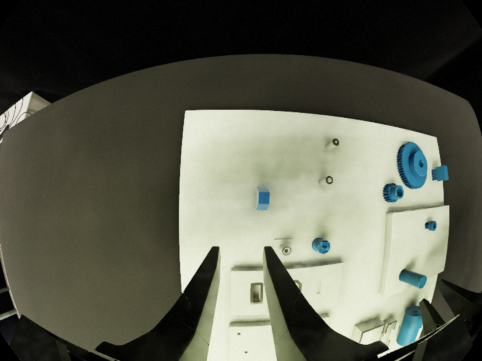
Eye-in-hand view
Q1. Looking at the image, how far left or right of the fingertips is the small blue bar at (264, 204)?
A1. My estimate is 1.9 centimetres to the right.

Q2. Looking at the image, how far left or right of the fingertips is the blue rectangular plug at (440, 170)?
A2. My estimate is 28.5 centimetres to the right.

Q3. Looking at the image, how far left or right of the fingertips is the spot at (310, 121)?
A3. My estimate is 7.5 centimetres to the right.

